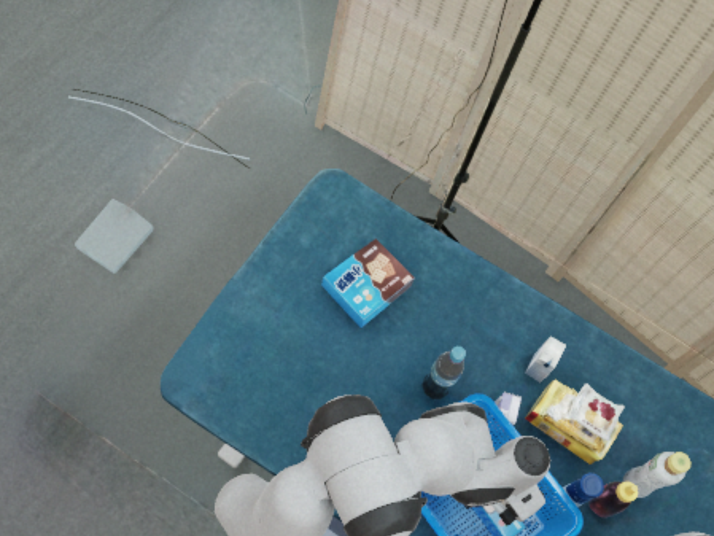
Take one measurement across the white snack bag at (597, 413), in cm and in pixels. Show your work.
True span ≈ 9.9 cm
Endpoints: (575, 399), (615, 424)
Span in pixels = √((615 - 575)² + (424 - 399)²) = 47 px
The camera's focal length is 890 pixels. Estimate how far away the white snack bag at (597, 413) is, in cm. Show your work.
Distance = focal length · true span / span in pixels = 890 · 9.9 / 47 = 187.5 cm
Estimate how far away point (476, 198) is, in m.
2.907
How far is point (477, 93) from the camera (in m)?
2.508
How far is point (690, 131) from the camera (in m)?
2.128
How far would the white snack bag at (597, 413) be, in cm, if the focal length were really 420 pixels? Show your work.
Distance = focal length · true span / span in pixels = 420 · 9.9 / 47 = 88.5 cm
